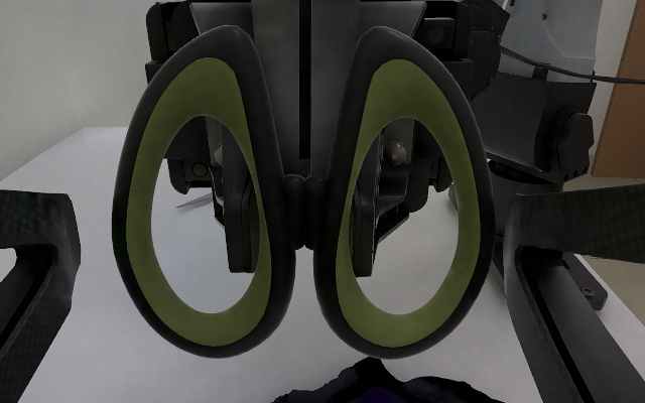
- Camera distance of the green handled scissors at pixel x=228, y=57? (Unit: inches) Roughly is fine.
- Roughly 3 inches.
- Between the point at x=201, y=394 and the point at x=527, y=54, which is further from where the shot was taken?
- The more distant is the point at x=527, y=54.
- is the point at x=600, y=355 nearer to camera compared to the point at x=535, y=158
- yes
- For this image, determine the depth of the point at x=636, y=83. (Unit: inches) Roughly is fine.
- That's 9 inches.
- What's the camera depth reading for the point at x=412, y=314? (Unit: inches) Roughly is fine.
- 3 inches.
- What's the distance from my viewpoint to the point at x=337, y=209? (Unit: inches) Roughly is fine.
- Estimated at 3 inches.
